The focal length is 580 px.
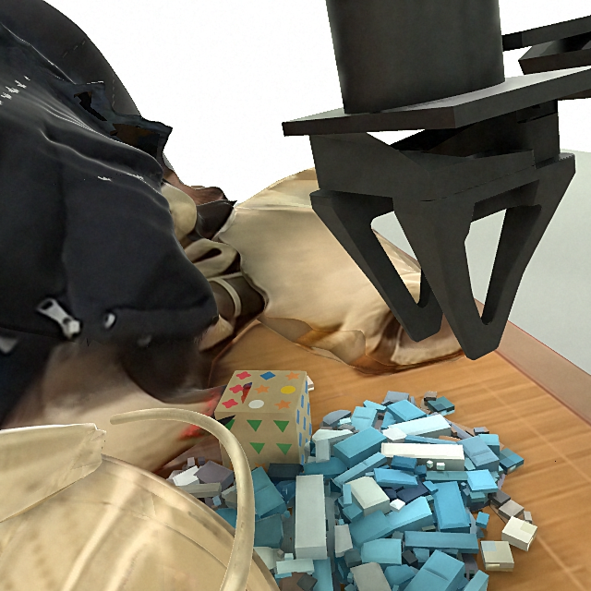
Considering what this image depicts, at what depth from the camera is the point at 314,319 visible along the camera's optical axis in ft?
1.850

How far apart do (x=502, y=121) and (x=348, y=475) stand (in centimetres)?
24.7

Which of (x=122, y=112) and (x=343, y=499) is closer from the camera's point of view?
(x=343, y=499)

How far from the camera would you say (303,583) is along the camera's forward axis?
1.025ft

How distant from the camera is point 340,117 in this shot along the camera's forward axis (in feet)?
0.670

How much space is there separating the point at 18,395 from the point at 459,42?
1.201ft

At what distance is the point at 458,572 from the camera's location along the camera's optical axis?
1.017ft

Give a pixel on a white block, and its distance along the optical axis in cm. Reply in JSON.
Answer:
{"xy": [521, 529], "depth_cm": 34.0}

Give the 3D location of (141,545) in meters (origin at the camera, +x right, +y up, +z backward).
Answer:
(-0.079, -0.128, -0.299)

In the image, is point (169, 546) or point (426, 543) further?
point (426, 543)

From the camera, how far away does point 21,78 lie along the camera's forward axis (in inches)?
21.72

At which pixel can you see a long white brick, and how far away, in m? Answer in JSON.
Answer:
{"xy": [315, 514], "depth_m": 0.345}

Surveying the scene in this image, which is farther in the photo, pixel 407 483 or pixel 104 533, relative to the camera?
pixel 407 483

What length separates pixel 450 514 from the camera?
34.8cm

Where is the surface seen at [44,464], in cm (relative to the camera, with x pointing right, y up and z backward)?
(-12.2, -8.2, -28.4)

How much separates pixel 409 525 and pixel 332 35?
0.895 ft

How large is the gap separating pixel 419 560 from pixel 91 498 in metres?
0.180

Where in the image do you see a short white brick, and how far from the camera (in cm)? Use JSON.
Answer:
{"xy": [366, 498], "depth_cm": 35.0}

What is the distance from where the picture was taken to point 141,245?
47.1cm

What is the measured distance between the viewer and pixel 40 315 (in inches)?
16.10
